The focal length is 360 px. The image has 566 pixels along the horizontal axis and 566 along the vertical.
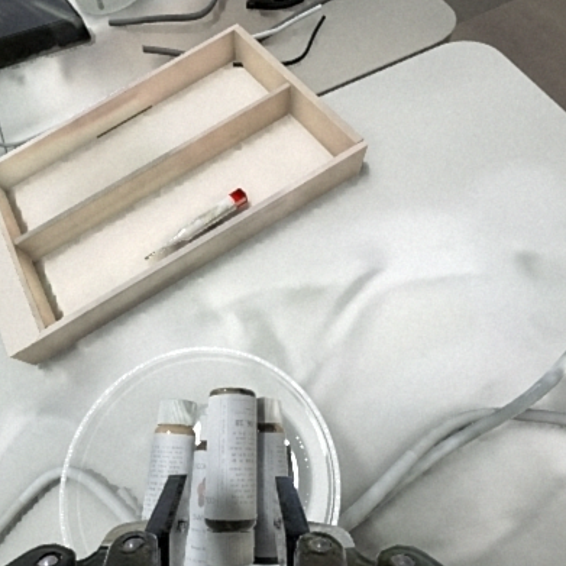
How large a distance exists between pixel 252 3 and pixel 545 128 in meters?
0.30

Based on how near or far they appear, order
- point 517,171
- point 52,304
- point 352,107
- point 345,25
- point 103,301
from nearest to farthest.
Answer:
point 103,301
point 52,304
point 517,171
point 352,107
point 345,25

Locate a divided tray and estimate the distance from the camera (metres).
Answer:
[54,255], 0.292 metres

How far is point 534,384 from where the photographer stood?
0.22 meters

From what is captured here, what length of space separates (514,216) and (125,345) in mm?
289

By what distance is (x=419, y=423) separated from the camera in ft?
0.71

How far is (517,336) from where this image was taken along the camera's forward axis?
0.24m

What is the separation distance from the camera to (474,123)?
1.079 ft

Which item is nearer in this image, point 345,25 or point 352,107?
point 352,107

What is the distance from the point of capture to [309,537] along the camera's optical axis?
0.279 ft

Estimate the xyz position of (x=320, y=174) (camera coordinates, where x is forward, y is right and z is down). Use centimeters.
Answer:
(28.1, 2.4, -7.3)

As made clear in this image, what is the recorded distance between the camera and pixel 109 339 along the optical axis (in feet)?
0.83

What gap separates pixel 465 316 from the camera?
250 mm

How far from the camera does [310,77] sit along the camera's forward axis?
1.218 feet

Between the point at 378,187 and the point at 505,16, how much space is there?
1664 millimetres

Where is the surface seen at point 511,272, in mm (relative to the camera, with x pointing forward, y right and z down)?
(263, 147, -2)

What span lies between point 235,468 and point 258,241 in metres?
0.18

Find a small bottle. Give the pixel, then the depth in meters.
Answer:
(223, 481), 0.146 meters

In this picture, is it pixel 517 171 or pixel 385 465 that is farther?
pixel 517 171
